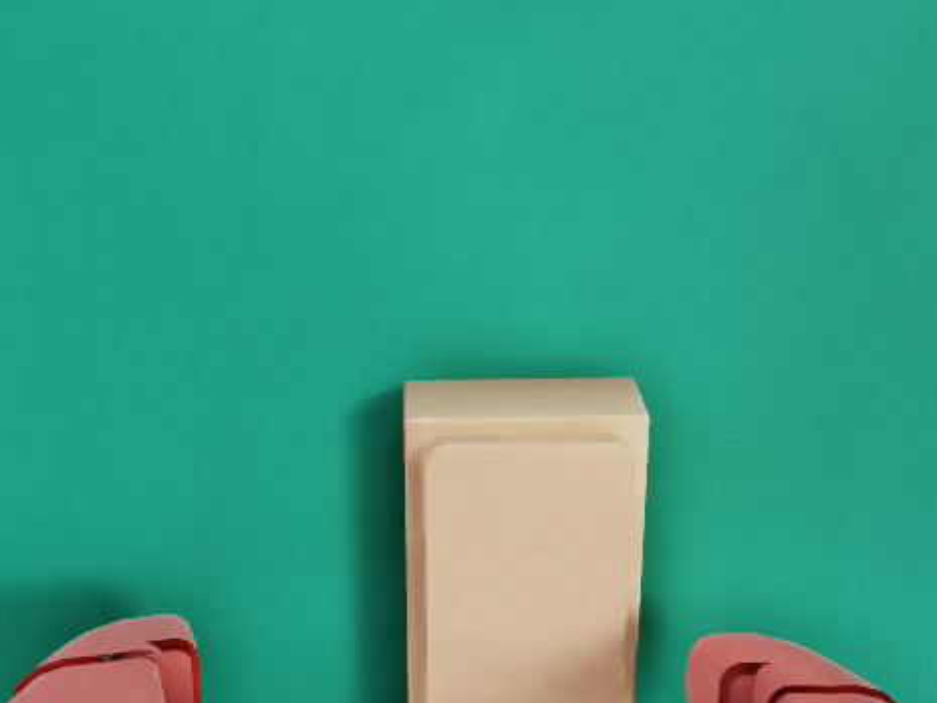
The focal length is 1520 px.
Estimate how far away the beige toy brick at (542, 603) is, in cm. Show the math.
True span ≈ 1.6 cm
Opposite edges: (407, 603), (638, 603)
Span in the image = 638 - 407 = 231 px
Depth = focal length × true span / span in the image = 1520 × 1.6 / 231 = 10.5 cm
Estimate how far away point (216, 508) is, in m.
0.109
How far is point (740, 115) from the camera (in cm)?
9.7
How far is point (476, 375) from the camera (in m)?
0.104
